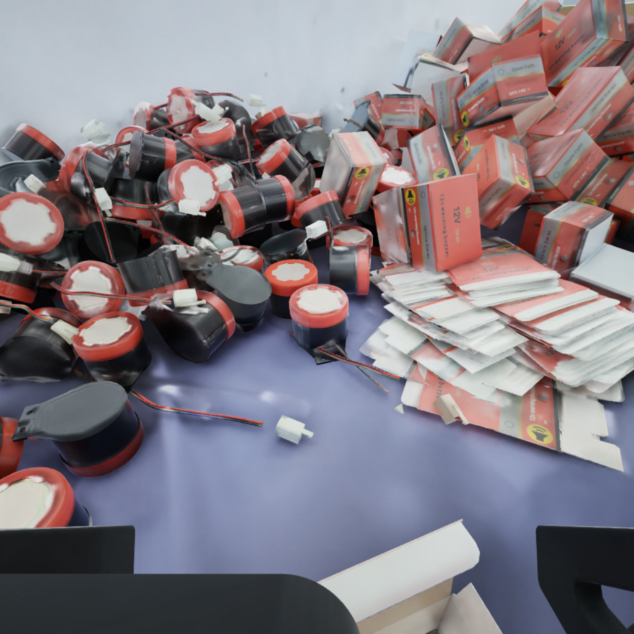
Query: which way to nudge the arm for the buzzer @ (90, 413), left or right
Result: left
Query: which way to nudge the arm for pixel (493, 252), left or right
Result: right
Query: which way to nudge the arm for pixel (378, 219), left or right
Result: right
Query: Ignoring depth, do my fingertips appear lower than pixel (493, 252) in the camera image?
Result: yes
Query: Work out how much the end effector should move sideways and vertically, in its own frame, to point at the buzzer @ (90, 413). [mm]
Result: left 151, then up 10
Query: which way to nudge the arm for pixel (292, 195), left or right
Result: left
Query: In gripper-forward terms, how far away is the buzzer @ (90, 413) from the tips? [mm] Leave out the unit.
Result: 161
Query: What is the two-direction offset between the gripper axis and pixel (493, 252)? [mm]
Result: right 174, then up 151
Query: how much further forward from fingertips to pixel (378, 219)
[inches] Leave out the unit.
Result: 13
